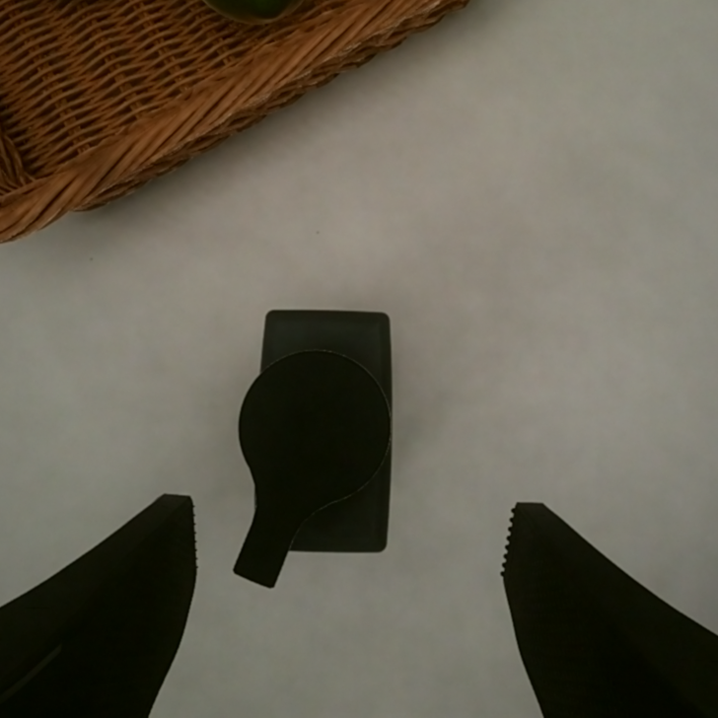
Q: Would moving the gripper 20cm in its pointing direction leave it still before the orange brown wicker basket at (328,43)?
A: Nope
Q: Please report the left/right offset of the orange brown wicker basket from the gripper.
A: Left: 0.9cm
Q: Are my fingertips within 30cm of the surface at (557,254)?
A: Yep
